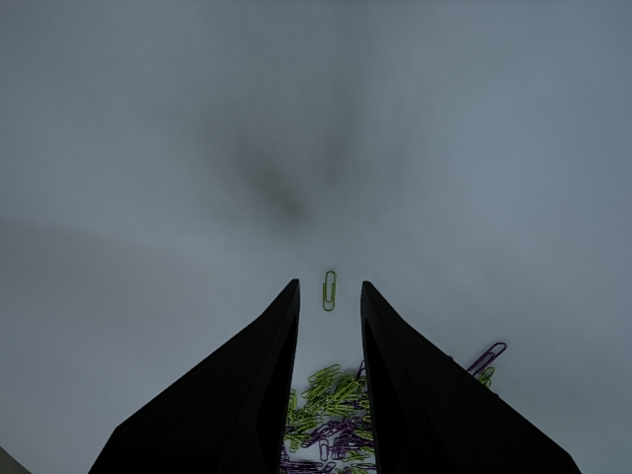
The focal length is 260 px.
What's the distance to the spot at [16, 467] from the camera position? (in cm) -> 32.4 centimetres.
Which sits closer to the camera, the spot at [368, 468] or the spot at [481, 436], in this frame? -> The spot at [481, 436].
Which one is more distant from the lens: the spot at [388, 433] or the spot at [441, 455]? -> The spot at [388, 433].
Let me check the distance from the spot at [368, 468] to the spot at [441, 455]. (in cm) -> 30.6 centimetres.
